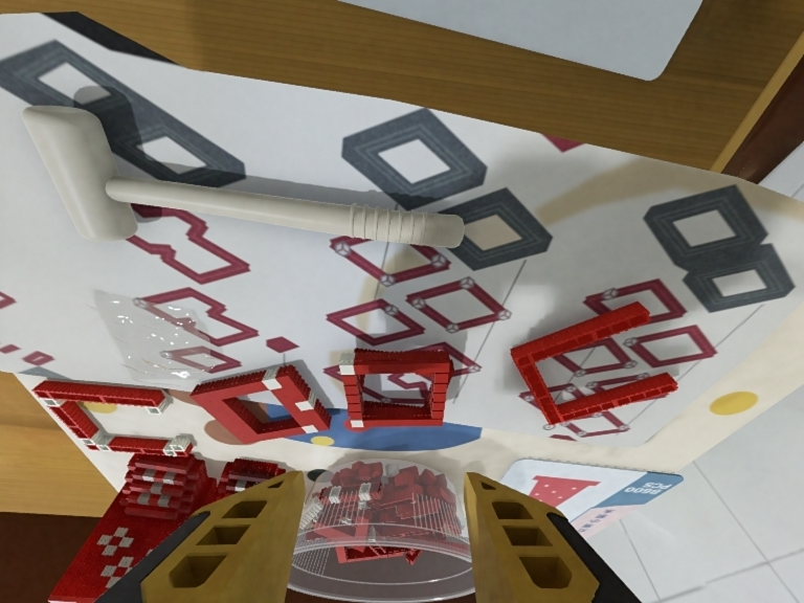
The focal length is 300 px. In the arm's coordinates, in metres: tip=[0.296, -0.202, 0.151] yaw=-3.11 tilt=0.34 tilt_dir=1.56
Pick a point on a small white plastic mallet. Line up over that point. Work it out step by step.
Small white plastic mallet: pixel (68, 142)
Where the gripper would land: (391, 366)
Gap right in the image: about -0.096 m
Gap up in the image: about 0.120 m
Image right, in the arm's axes = (cos(yaw), sin(yaw)) = (cos(-3.11), sin(-3.11)) = (-1.000, -0.032)
Image up, in the arm's axes = (-sin(yaw), cos(yaw)) = (0.032, -1.000)
Move = gap right * image right + gap up * image up = -0.096 * (-1.000, -0.032) + 0.120 * (0.032, -1.000) = (0.100, -0.117) m
New position = tip + move = (0.296, -0.202) + (0.100, -0.117) = (0.396, -0.319) m
Length of the move = sqrt(0.100^2 + (-0.117)^2) = 0.154 m
Already lined up (within 0.02 m)? 0.154 >= 0.02, so no
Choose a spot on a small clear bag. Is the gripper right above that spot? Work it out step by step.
Small clear bag: pixel (127, 324)
Where the gripper would land: (391, 366)
Gap right in the image: about -0.137 m
Gap up in the image: about 0.034 m
Image right, in the arm's axes = (cos(yaw), sin(yaw)) = (cos(-3.11), sin(-3.11)) = (-1.000, -0.032)
Image up, in the arm's axes = (-sin(yaw), cos(yaw)) = (0.032, -1.000)
Move = gap right * image right + gap up * image up = -0.137 * (-1.000, -0.032) + 0.034 * (0.032, -1.000) = (0.138, -0.030) m
New position = tip + move = (0.296, -0.202) + (0.138, -0.030) = (0.434, -0.232) m
Length of the move = sqrt(0.138^2 + (-0.030)^2) = 0.141 m
Lined up (within 0.02 m)? 0.141 >= 0.02, so no
